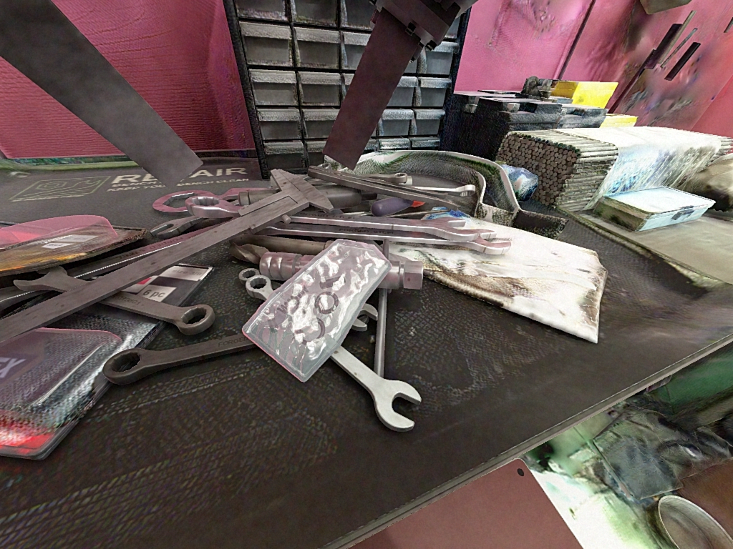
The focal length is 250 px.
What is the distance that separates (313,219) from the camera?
0.709 feet

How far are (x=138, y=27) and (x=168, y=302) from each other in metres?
0.421

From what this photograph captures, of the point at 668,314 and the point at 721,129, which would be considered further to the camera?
the point at 721,129

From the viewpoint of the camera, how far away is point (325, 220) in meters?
0.216

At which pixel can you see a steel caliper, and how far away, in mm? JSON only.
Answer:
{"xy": [280, 206], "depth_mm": 213}

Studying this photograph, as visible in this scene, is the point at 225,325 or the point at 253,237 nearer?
the point at 225,325

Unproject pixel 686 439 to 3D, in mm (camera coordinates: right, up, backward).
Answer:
(992, -511, -771)

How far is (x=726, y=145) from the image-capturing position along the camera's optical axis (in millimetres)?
359

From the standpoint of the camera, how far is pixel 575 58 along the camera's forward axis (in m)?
0.561

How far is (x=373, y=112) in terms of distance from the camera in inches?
5.67

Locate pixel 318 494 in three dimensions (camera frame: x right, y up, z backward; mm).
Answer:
(-17, -80, -90)

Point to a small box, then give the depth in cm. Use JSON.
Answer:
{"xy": [639, 218], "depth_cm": 28.2}

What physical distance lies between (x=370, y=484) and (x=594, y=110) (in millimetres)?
558

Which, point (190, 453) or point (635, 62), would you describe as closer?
point (190, 453)

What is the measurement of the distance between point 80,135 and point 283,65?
343 millimetres

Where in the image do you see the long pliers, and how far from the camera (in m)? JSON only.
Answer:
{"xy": [323, 174], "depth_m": 0.248}

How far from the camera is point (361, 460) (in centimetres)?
10.0

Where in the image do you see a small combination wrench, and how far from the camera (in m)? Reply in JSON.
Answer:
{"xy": [391, 390], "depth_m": 0.119}

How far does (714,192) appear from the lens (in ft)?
1.056

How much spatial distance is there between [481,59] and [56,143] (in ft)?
2.427

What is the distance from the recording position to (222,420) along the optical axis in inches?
4.54

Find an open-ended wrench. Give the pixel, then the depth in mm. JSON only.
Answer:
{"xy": [429, 226], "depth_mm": 218}
